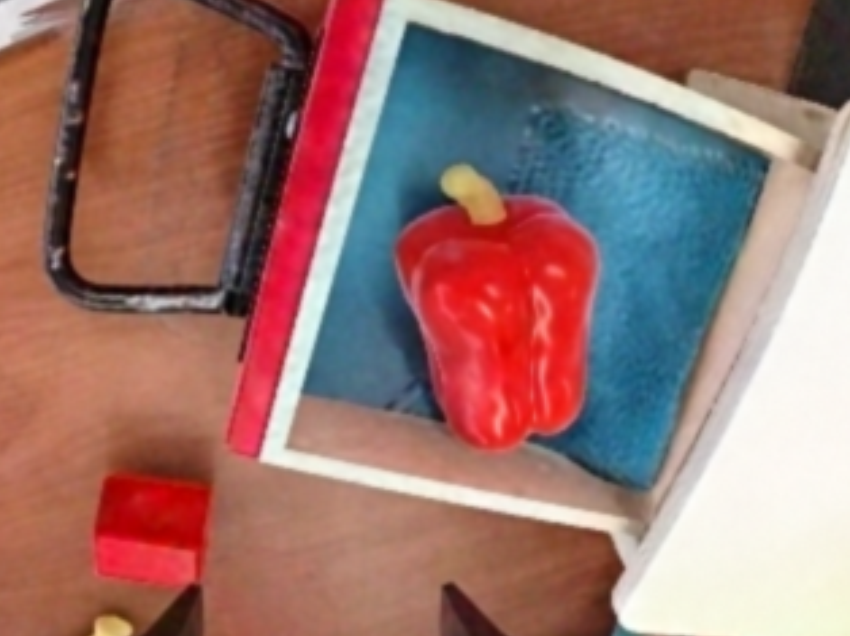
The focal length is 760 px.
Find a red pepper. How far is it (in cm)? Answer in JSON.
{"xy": [521, 304], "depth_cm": 16.2}
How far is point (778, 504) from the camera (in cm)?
16.7
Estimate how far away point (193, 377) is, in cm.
26.6
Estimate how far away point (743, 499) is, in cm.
16.5
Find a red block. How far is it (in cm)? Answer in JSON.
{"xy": [142, 537], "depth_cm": 25.3}
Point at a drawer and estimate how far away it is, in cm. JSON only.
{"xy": [312, 161], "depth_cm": 14.8}
